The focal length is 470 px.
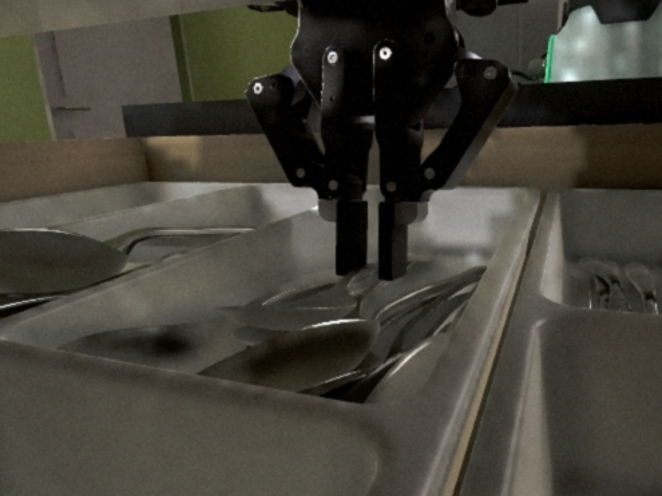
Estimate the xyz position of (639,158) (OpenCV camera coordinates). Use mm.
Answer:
(203, -59, 279)

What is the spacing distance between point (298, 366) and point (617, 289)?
0.16 m

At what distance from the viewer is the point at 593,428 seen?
0.362 feet

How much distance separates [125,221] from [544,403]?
269 millimetres

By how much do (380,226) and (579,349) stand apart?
119mm

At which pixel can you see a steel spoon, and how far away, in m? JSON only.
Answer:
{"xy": [277, 318], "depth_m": 0.153}

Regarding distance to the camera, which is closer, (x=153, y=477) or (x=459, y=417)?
(x=459, y=417)

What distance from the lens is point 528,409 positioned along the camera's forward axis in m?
0.08

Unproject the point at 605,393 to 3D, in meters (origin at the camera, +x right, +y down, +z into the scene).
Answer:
(0.069, 0.037, 0.108)

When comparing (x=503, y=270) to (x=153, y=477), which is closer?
(x=153, y=477)

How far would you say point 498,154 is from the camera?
12.65 inches

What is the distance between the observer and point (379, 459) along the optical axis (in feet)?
0.23

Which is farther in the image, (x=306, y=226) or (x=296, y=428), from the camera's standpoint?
(x=306, y=226)

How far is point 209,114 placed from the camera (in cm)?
44.5

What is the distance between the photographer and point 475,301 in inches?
4.73

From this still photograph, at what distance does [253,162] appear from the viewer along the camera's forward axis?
1.382 feet

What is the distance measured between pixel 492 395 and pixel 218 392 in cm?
5.1

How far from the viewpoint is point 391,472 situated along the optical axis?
2.53 inches
